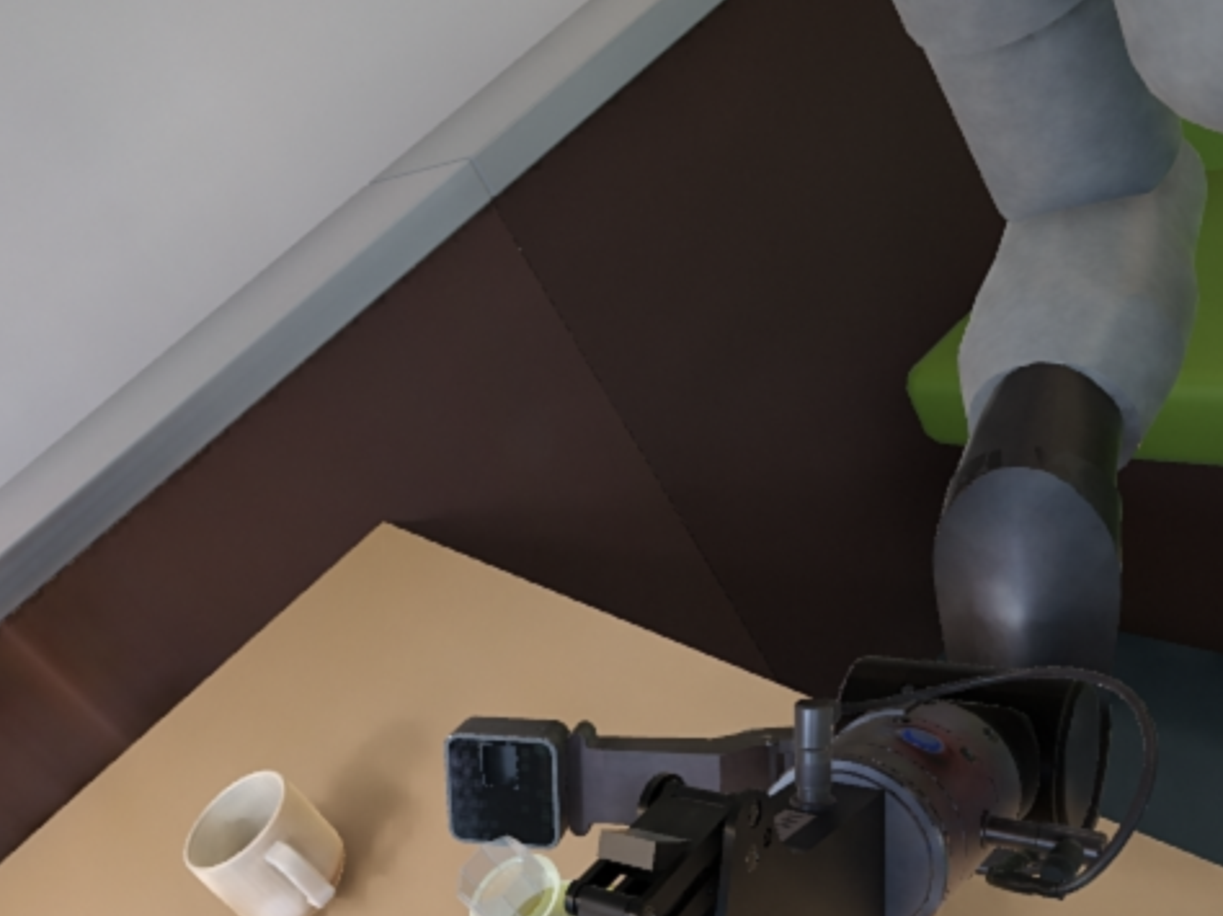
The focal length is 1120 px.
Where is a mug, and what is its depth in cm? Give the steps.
Pixel: (256, 857)
Edge pixels: (222, 898), (313, 807)
Size in the image = √((313 − 222)² + (898 − 807)²) = 129 px
Physical size ≈ 8.3 cm
Depth = focal length × physical size / size in the image = 1120 × 8.3 / 129 = 72.1 cm
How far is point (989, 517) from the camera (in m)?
0.458
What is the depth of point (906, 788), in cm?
31.2
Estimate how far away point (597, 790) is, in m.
0.394
